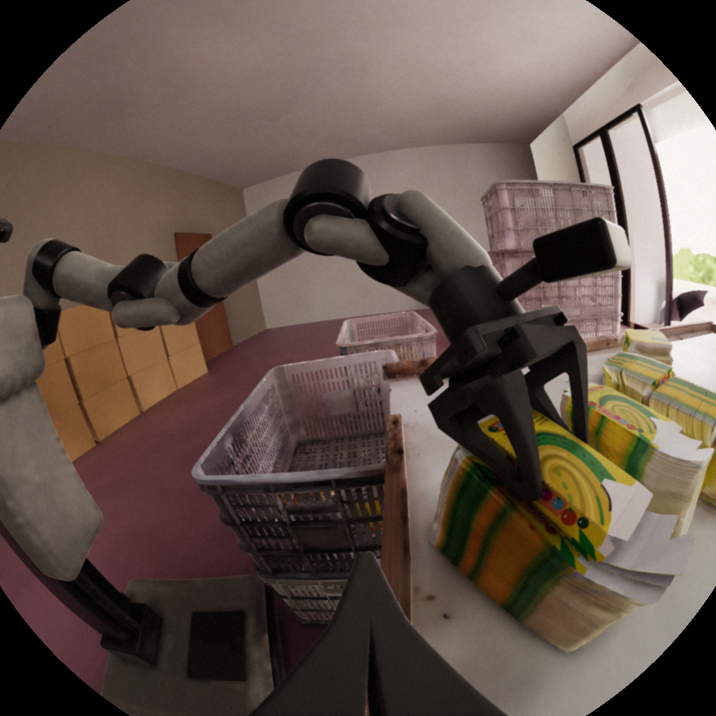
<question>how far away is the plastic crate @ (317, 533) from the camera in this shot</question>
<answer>The plastic crate @ (317, 533) sits about 45.7 cm away.</answer>
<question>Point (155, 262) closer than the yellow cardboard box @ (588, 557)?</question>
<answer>No.</answer>
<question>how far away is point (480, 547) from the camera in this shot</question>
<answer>It's roughly 17.1 cm from the lens.</answer>
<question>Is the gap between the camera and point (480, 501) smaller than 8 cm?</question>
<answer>No.</answer>
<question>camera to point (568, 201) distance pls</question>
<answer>It's roughly 87.7 cm from the lens.</answer>
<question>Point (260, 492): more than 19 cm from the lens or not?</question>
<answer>Yes.</answer>
